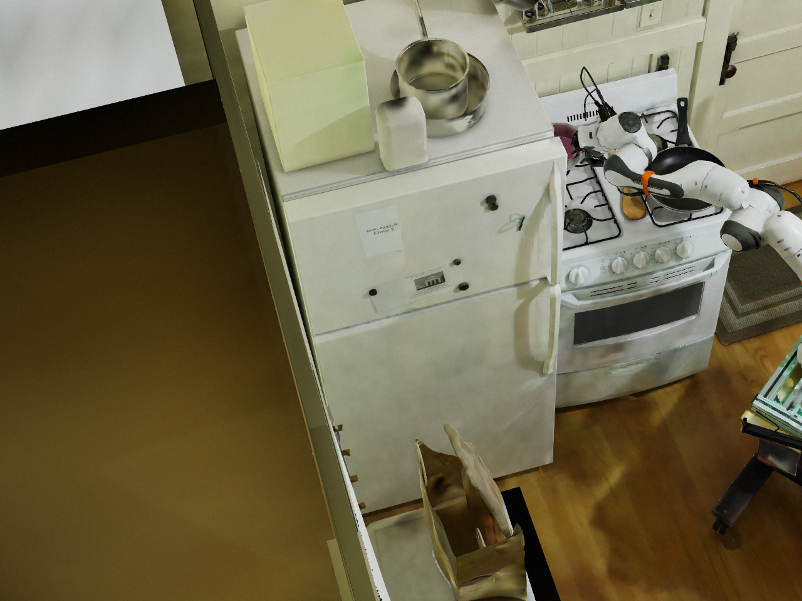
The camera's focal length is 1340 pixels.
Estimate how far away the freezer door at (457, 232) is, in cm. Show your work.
Actual size ≈ 71.7 cm
Opposite edges: (296, 267), (564, 209)
Size in the image = √((564 − 296)² + (267 − 209)²) = 274 px
Depth = focal length × actual size ÷ size in the image = 1340 × 71.7 ÷ 274 = 350.6 cm
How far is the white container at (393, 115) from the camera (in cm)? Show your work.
Actual size ≈ 12.3 cm
Opposite edges: (377, 135), (425, 130)
Size in the image = √((425 − 377)² + (135 − 130)²) = 48 px
Depth = focal length × actual size ÷ size in the image = 1340 × 12.3 ÷ 48 = 343.4 cm
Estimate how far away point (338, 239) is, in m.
3.417
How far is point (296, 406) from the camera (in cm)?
284.8
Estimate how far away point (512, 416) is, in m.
4.356
